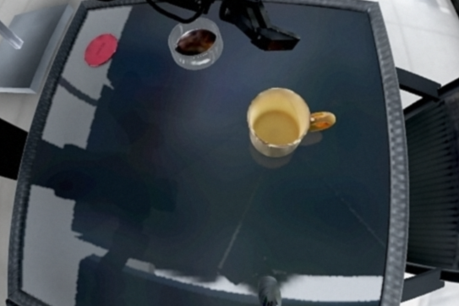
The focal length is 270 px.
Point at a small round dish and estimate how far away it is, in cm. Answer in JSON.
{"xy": [183, 41], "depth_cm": 52.8}
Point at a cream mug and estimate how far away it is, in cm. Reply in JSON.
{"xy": [281, 116], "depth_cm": 46.9}
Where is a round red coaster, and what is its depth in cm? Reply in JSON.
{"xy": [99, 50], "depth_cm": 56.7}
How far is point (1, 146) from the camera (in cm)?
51.3
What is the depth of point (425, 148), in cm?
59.2
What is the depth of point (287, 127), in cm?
46.0
